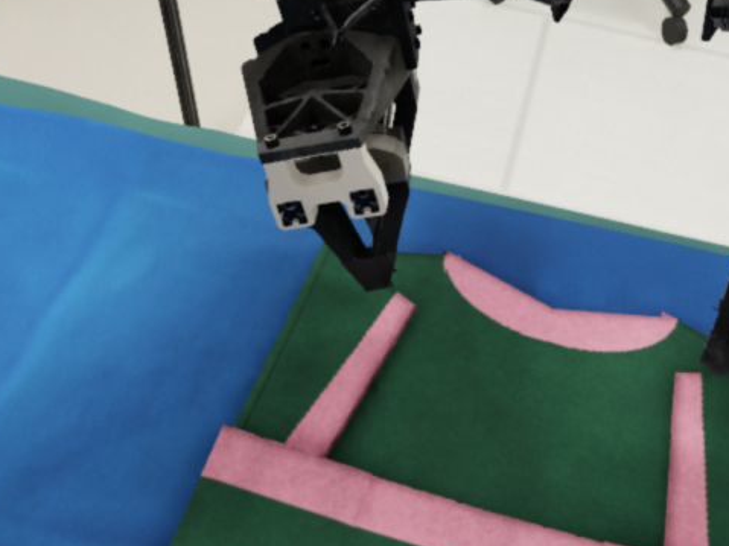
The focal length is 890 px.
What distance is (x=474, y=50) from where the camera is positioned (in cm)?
174.0

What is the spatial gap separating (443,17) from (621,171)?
50.0 cm

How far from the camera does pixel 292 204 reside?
0.36 meters

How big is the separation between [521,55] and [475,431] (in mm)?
1396

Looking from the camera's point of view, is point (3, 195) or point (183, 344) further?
point (3, 195)

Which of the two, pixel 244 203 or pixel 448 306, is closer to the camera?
pixel 448 306

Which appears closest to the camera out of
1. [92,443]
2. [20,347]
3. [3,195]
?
[92,443]

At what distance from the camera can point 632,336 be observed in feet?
1.62

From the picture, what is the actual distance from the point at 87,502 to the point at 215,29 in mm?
1437

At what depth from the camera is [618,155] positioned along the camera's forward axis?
158.8 cm

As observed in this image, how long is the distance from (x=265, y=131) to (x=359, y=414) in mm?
170

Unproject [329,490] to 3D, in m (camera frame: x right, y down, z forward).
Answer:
(-0.017, 0.105, 0.430)

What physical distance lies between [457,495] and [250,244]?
0.19m

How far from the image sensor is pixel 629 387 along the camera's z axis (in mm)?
476

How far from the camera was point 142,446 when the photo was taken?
0.46m

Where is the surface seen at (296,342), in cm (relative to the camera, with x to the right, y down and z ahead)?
(-3.6, 3.8, 48.4)

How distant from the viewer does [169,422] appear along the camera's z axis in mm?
466

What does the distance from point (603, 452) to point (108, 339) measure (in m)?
0.27

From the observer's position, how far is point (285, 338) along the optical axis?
0.49 m

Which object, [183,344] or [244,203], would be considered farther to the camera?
[244,203]

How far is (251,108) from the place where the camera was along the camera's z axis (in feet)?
1.22

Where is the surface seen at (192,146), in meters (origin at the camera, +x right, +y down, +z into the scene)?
(-0.107, -0.079, 0.577)

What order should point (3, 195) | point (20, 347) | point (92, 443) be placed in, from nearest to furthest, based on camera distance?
point (92, 443) < point (20, 347) < point (3, 195)
